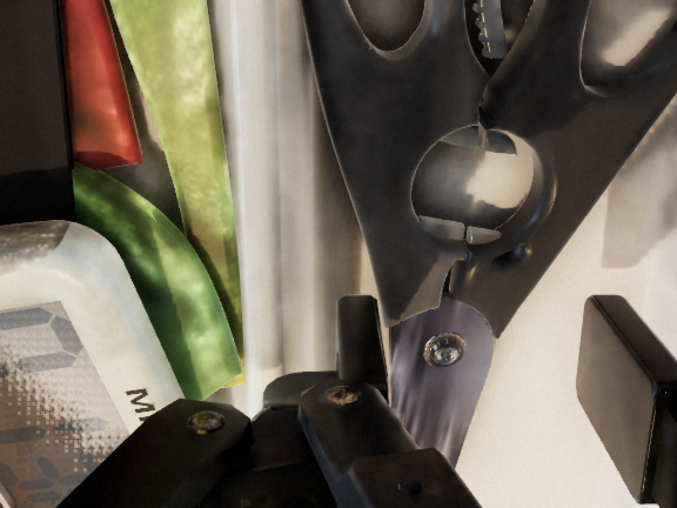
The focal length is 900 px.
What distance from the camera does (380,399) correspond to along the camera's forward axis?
0.123 metres

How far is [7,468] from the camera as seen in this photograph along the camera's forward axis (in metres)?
0.190

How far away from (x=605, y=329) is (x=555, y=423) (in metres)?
0.060

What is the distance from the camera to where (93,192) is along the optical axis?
0.563ft

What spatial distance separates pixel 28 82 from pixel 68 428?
69 mm

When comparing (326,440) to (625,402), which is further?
(625,402)

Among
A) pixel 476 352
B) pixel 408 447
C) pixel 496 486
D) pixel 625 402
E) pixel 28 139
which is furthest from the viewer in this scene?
pixel 496 486

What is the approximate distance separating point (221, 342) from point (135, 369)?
20mm

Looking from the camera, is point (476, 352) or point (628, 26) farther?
point (476, 352)

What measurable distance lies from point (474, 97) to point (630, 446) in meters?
0.065

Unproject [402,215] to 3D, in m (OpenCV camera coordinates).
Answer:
(0.012, -0.007, 0.170)

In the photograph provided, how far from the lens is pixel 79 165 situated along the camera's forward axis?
172 mm

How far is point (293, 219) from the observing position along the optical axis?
0.150 metres

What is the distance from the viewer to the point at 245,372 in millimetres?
195

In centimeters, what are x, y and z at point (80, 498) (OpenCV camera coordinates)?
(-2.9, 2.7, 10.1)

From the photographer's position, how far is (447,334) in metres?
0.188

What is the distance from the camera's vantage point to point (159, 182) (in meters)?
0.180

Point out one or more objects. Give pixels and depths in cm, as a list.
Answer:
- red utensil (91, 37): 16.1 cm
- black handled scissors (438, 375): 19.4 cm
